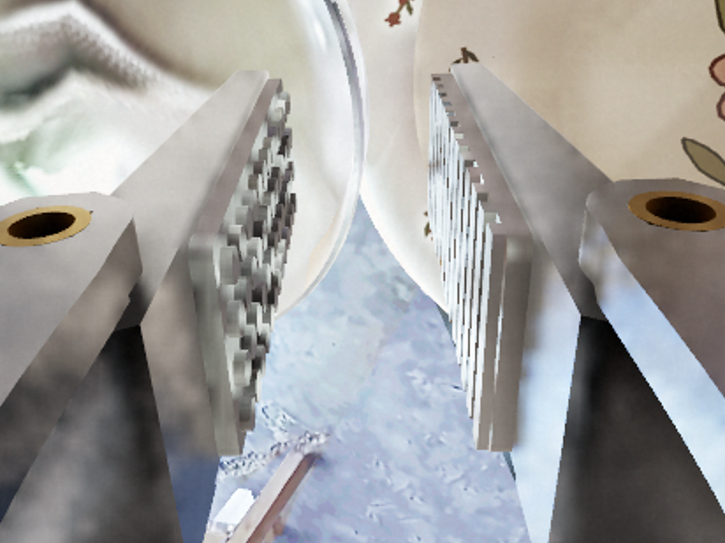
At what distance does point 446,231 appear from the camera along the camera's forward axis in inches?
3.36

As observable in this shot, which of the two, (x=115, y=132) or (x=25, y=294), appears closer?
(x=25, y=294)

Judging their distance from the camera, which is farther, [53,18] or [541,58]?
[541,58]

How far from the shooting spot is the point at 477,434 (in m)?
0.063

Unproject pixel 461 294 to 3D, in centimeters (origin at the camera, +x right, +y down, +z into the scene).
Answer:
(1.0, 0.2, 7.2)

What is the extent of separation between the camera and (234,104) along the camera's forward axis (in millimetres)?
84

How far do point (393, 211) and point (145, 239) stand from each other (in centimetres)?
18.6

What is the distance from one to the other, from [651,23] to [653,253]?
19.2 cm

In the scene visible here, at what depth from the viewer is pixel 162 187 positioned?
61mm

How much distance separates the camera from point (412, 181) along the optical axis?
0.767 ft

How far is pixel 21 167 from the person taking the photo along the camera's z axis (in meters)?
0.180

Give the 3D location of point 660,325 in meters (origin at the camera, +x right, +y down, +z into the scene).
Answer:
(0.014, 0.003, 0.034)

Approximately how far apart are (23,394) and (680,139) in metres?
0.217

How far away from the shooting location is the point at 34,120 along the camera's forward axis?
0.178m

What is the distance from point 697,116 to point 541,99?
1.78 inches

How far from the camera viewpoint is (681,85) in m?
0.206

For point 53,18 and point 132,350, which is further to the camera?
point 53,18

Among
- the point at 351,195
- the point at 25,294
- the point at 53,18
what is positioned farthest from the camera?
the point at 53,18

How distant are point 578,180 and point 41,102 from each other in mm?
158

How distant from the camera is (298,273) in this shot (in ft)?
0.508

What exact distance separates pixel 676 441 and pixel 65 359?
37 mm

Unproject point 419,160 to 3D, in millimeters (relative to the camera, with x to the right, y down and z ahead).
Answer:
(19, -37, 232)

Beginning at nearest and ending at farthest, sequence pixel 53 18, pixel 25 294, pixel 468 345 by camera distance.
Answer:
pixel 25 294 → pixel 468 345 → pixel 53 18
